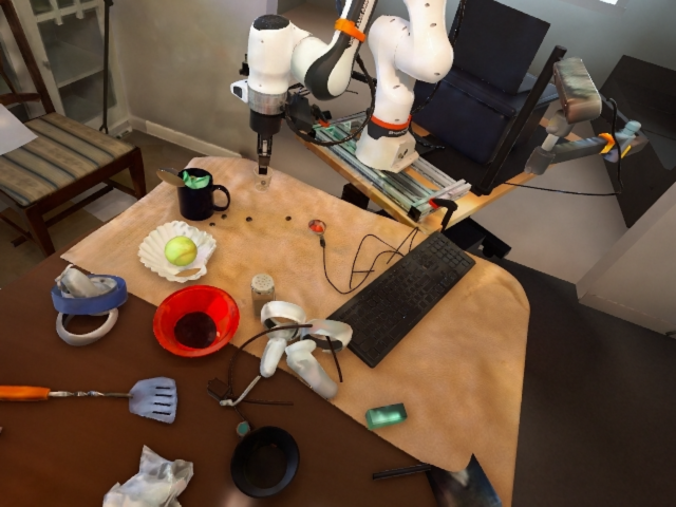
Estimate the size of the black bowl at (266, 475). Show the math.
Real span ~ 9.5 cm
Opposite edges: (241, 439), (288, 485)
Span in the image = sqrt((288 - 241)**2 + (485 - 439)**2) = 66 px
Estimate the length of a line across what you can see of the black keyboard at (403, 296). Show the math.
Real span ~ 13.3 cm
Opposite edges: (381, 274), (423, 316)
Span in the image = sqrt((423 - 381)**2 + (316 - 274)**2) = 59 px
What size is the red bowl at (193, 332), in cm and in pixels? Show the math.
Real span ~ 14.4 cm
Opposite edges: (153, 321), (238, 321)
Span in the image = 238 - 153 = 85 px
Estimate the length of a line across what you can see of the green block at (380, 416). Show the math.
Real span ~ 7.0 cm
Opposite edges: (366, 419), (406, 411)
Span in the image = sqrt((406 - 366)**2 + (419 - 411)**2) = 41 px
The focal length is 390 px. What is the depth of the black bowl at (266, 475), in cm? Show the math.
Distance = focal length * real span / span in the image = 390 * 9.5 / 66 = 56.1 cm
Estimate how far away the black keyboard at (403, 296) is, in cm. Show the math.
Distance = focal length * real span / span in the image = 390 * 13.3 / 59 = 87.9 cm
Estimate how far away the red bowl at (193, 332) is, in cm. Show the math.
Distance = focal length * real span / span in the image = 390 * 14.4 / 85 = 66.1 cm
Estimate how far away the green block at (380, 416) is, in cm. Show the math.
Distance = focal length * real span / span in the image = 390 * 7.0 / 41 = 66.6 cm
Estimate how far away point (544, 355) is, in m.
1.865
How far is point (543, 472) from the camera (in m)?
1.477
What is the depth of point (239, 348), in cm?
71.2
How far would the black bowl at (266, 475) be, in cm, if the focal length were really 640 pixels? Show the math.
Distance = focal length * real span / span in the image = 640 * 9.5 / 66 = 92.1 cm
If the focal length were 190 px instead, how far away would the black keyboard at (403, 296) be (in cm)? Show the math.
Distance = focal length * real span / span in the image = 190 * 13.3 / 59 = 42.8 cm
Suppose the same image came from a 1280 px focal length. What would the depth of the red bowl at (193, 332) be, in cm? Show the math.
Distance = focal length * real span / span in the image = 1280 * 14.4 / 85 = 216.8 cm
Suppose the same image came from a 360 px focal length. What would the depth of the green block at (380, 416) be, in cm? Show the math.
Distance = focal length * real span / span in the image = 360 * 7.0 / 41 = 61.5 cm
